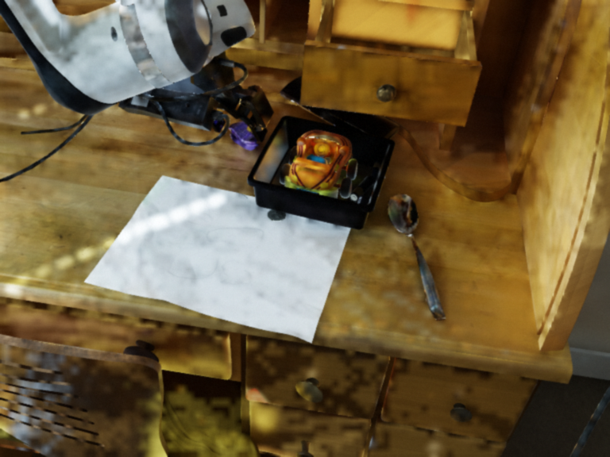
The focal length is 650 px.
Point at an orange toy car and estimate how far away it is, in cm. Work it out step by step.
Location: (321, 170)
Edges: (289, 155), (357, 170)
Size in the image = √((357 - 289)² + (170 - 155)²) = 70 px
Physical size ≈ 9.8 cm
Depth = focal length × physical size / size in the image = 650 × 9.8 / 70 = 91.0 cm
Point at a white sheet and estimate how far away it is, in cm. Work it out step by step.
Location: (229, 232)
Edges: (124, 227), (331, 283)
Size in the image = √((331 - 124)² + (283 - 227)²) = 214 px
Physical size ≈ 27.7 cm
Depth = focal length × physical size / size in the image = 650 × 27.7 / 214 = 84.1 cm
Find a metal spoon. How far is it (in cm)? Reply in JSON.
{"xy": [397, 216], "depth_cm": 88.2}
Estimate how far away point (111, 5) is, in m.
0.66
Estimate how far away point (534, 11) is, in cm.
94.8
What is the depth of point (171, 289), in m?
0.75
